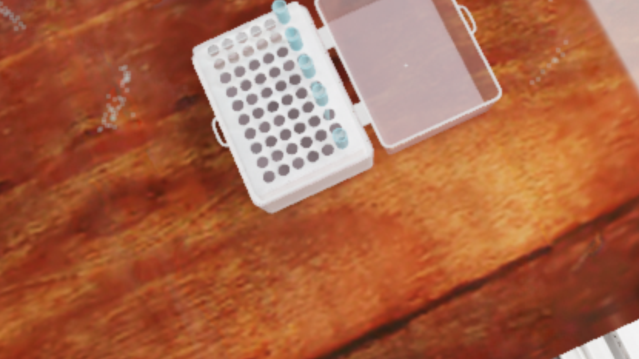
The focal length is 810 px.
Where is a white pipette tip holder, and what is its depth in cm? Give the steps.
Position in the image: (407, 48)
Endpoints: (217, 137), (473, 20)
Size in the image = sqrt((473 - 217)^2 + (137 - 20)^2) = 281 px
True size ≈ 19.1 cm
Depth = focal length * true size / size in the image = 810 * 19.1 / 281 = 55.1 cm
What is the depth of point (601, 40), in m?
0.584
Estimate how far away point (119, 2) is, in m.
0.621
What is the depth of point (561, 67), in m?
0.583
